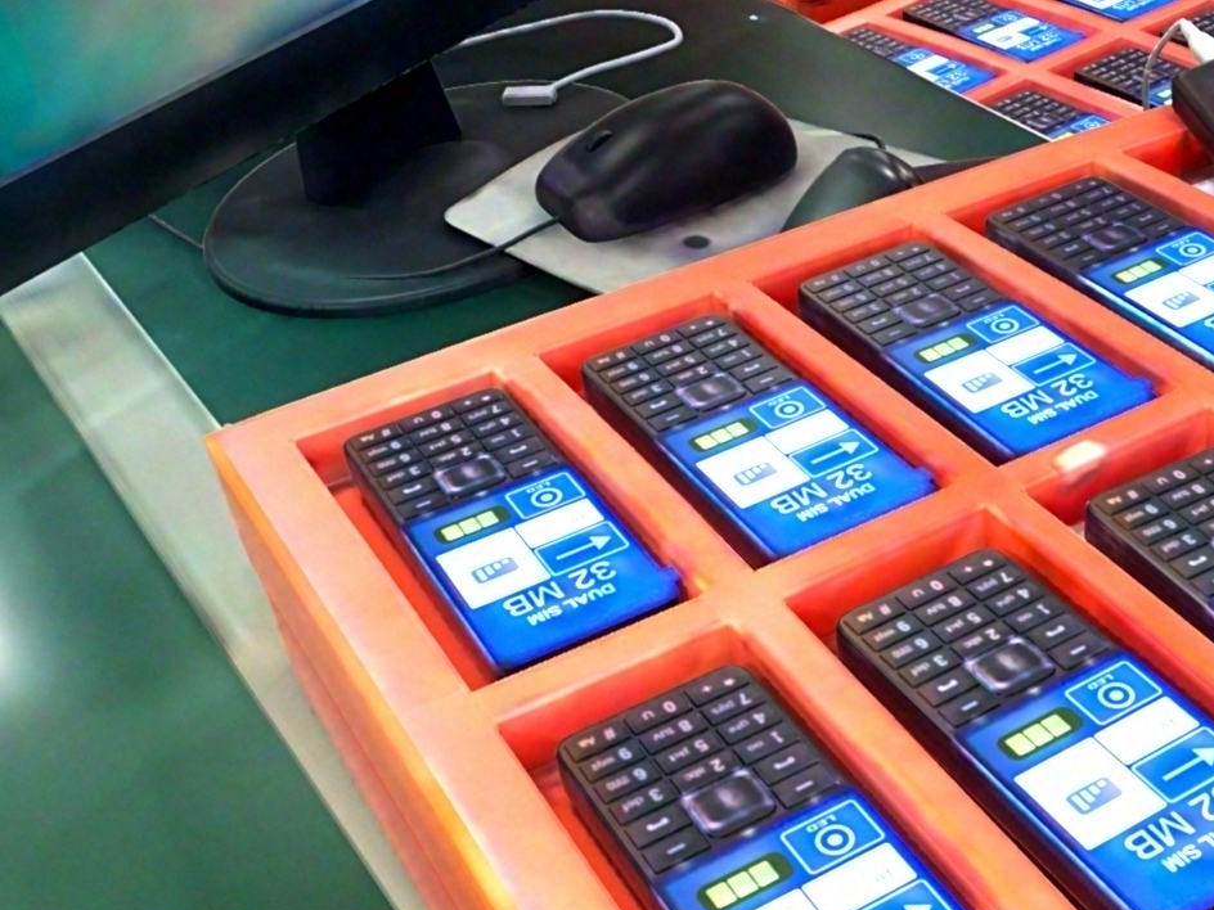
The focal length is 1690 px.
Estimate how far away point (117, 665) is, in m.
0.516
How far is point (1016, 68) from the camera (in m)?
0.925
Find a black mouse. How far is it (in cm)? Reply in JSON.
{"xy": [729, 158], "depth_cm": 69.0}
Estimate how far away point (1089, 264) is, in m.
0.501
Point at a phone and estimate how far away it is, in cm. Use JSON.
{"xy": [1213, 102], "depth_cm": 55.9}
